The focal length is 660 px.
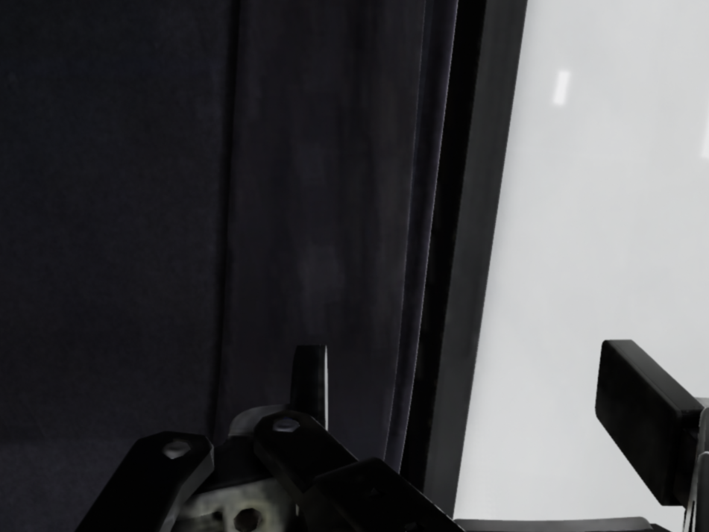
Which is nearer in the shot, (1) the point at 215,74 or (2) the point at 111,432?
(1) the point at 215,74

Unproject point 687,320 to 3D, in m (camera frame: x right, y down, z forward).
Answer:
(0.142, 0.023, 0.285)

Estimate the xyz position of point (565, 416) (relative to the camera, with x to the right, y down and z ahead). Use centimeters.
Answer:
(9.6, 6.8, 30.2)

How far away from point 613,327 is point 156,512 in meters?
0.24

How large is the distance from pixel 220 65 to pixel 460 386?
17.5cm

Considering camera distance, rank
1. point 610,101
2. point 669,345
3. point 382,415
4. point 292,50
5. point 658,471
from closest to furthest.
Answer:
point 658,471 → point 292,50 → point 382,415 → point 610,101 → point 669,345

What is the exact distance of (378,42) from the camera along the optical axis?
18.6 centimetres

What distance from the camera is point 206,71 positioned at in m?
0.19

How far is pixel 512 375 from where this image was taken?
299 mm

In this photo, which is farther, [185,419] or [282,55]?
[185,419]

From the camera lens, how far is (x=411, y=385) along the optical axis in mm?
216

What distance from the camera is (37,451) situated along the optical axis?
22.8cm

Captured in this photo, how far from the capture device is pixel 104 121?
199 mm

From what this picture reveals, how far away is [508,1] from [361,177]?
0.366 feet

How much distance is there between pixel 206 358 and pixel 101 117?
0.268 feet

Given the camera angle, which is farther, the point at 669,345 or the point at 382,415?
the point at 669,345

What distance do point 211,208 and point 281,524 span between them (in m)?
0.11

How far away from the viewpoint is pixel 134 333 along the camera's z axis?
21.5cm

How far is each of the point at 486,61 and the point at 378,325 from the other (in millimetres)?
121

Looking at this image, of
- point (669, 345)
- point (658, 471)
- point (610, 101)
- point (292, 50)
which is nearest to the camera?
point (658, 471)

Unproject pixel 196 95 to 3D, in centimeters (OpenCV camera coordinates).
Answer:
(-4.7, -5.0, 19.6)

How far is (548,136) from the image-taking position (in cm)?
27.1

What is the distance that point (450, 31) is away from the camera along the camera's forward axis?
188mm
